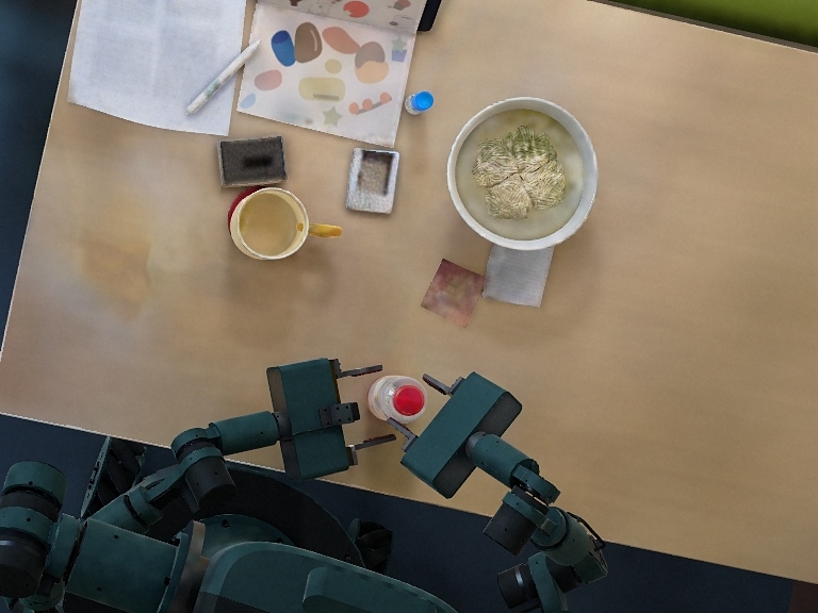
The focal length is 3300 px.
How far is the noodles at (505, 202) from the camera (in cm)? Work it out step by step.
Physical size ≈ 5.9 cm
Opposite edges: (488, 211), (527, 192)
Apparent size = √((527 - 488)² + (211 - 192)²) = 43 px
Distance from the camera = focal length · physical size / apparent size = 3300 · 5.9 / 43 = 452.8 cm
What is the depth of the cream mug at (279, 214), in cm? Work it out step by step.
Physical size ≈ 9.2 cm
Opposite edges: (269, 187), (294, 252)
Apparent size = √((294 - 269)² + (252 - 187)²) = 70 px
Distance from the camera = focal length · physical size / apparent size = 3300 · 9.2 / 70 = 433.7 cm
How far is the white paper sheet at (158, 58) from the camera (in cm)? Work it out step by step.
Physical size ≈ 20.7 cm
Opposite edges: (74, 48), (226, 67)
Apparent size = √((226 - 74)² + (67 - 48)²) = 153 px
Distance from the camera = focal length · physical size / apparent size = 3300 · 20.7 / 153 = 446.5 cm
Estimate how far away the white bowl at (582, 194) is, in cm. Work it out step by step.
Physical size ≈ 20.7 cm
Opposite edges: (470, 120), (579, 228)
Apparent size = √((579 - 470)² + (228 - 120)²) = 153 px
Distance from the camera = focal length · physical size / apparent size = 3300 · 20.7 / 153 = 446.5 cm
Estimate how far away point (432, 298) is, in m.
4.52
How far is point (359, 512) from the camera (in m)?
5.25
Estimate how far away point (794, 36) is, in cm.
494.6
